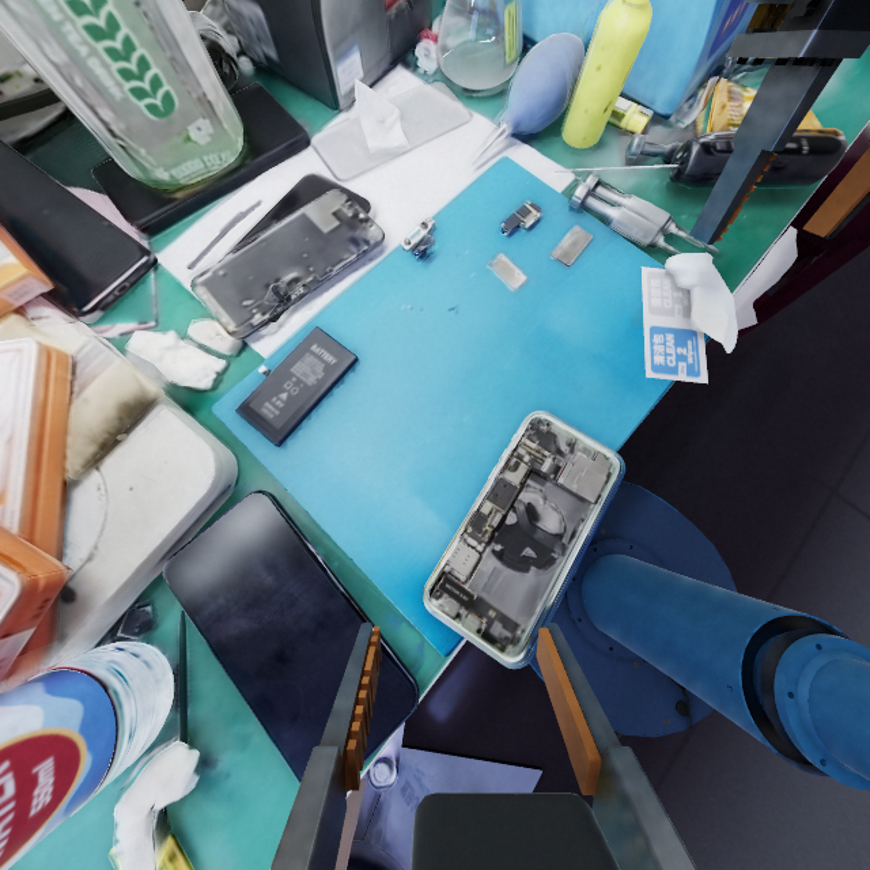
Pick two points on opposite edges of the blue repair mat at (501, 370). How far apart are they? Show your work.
Real size ~ 32.1 cm
Opposite edges: (327, 534), (634, 246)
Size in the image = sqrt((634 - 327)**2 + (534 - 246)**2) = 421 px
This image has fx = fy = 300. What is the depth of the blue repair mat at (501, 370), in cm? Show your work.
Distance from the camera = focal length * real size / size in the image = 300 * 32.1 / 421 = 22.9 cm
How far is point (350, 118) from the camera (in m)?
0.28
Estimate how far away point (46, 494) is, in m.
0.17
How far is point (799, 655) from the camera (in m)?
0.33
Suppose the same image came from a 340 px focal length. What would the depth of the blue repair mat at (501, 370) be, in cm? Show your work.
Distance from the camera = focal length * real size / size in the image = 340 * 32.1 / 421 = 25.9 cm
